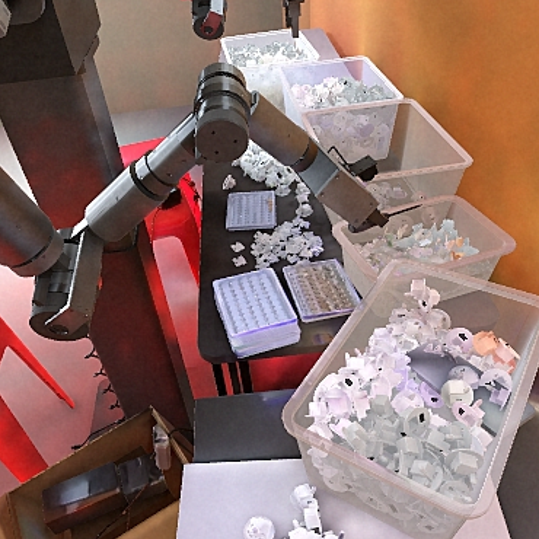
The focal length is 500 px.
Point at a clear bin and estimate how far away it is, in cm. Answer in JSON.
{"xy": [382, 405], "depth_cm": 51.0}
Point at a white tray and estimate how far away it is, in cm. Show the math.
Position in the image: (268, 311)
Edge pixels: (221, 310), (285, 293)
Apparent size = sqrt((285 - 221)**2 + (310 - 293)**2) = 66 px
Real size ~ 9.8 cm
Depth = focal length * real size / apparent size = 500 * 9.8 / 66 = 74.2 cm
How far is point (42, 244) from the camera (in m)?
0.599
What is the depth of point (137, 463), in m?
0.857
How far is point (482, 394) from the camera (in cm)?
54.7
